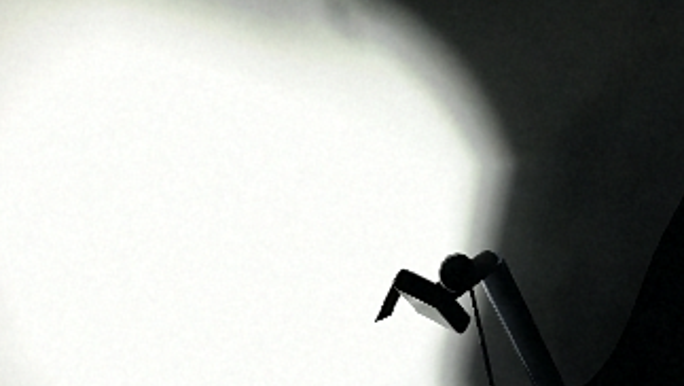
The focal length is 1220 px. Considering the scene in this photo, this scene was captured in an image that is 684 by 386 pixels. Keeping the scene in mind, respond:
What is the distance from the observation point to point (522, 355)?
0.87 metres

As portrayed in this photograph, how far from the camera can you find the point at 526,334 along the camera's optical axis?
0.86 m

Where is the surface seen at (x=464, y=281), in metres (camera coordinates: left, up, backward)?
(-0.073, -0.053, -0.743)

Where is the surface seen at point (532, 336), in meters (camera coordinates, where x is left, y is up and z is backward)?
(-0.131, -0.099, -0.864)

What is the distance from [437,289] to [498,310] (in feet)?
0.42

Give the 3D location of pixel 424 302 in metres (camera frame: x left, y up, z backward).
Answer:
(-0.049, -0.065, -0.741)

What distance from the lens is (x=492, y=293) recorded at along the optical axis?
2.778 feet

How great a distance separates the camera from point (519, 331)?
2.822 ft

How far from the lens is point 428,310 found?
0.76m

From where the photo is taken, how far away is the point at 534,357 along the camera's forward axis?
871 mm

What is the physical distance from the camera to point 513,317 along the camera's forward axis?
854 mm

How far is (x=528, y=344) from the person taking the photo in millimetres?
865

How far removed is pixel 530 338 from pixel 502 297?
40 millimetres

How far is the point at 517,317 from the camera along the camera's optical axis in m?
0.85
